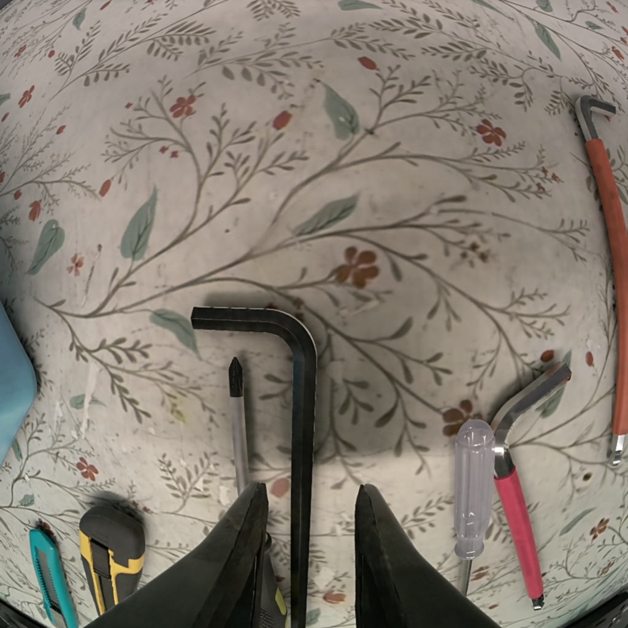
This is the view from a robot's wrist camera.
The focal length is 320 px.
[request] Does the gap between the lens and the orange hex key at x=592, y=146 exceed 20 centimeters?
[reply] no
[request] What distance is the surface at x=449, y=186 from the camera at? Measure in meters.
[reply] 0.115 meters
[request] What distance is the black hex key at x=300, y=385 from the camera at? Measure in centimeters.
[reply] 10.8 centimeters
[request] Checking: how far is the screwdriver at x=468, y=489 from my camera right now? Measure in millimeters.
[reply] 103 millimeters
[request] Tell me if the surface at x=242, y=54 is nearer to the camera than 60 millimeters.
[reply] no
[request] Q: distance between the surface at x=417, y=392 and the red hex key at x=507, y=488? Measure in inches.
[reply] 2.5 inches
